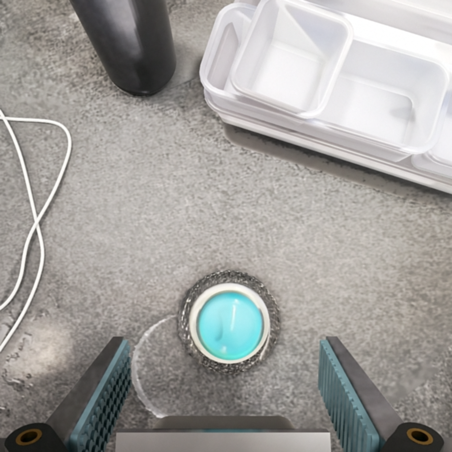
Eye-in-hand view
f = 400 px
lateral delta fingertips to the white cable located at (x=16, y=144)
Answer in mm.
left 196
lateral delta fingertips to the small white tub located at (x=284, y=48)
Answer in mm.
right 51
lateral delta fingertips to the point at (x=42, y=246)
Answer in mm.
left 166
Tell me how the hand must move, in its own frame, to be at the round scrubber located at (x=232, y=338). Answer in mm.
right 6, then down 52, then forward 120
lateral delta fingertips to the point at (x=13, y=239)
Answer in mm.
left 194
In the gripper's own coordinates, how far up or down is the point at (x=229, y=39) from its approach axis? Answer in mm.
up 184
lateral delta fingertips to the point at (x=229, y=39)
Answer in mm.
right 3
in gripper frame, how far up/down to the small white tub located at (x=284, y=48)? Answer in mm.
up 178
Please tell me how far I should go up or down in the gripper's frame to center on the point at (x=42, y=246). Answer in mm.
up 5
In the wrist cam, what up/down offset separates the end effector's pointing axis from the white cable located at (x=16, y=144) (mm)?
up 97
